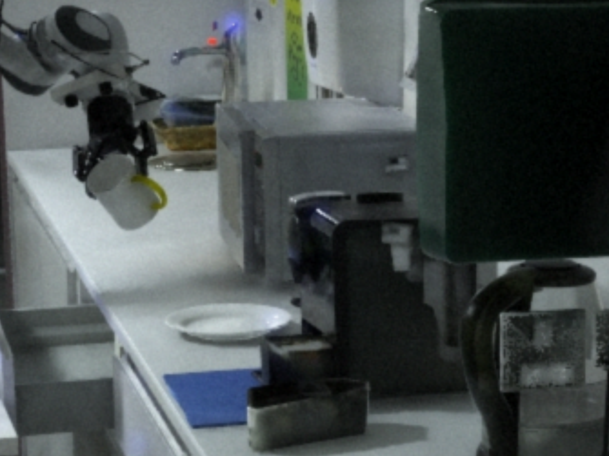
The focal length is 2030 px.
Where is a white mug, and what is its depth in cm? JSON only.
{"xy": [137, 200], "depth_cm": 327.6}
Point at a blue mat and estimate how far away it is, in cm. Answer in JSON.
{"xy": [215, 391], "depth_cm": 269.2}
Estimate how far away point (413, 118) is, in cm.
342.3
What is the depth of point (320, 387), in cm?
256.5
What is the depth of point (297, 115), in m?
3.46
